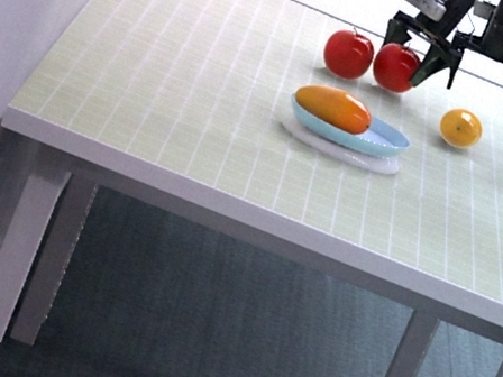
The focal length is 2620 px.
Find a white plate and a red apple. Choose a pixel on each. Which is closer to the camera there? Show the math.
White plate: at (304, 131), depth ~ 369.4 cm
Red apple: at (387, 61), depth ~ 422.1 cm
Compare the depths: 369.4 < 422.1
Closer: white plate
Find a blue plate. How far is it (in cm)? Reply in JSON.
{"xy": [386, 146], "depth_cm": 368.8}
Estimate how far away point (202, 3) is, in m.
4.308
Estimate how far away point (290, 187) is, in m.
3.425
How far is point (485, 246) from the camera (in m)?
3.572
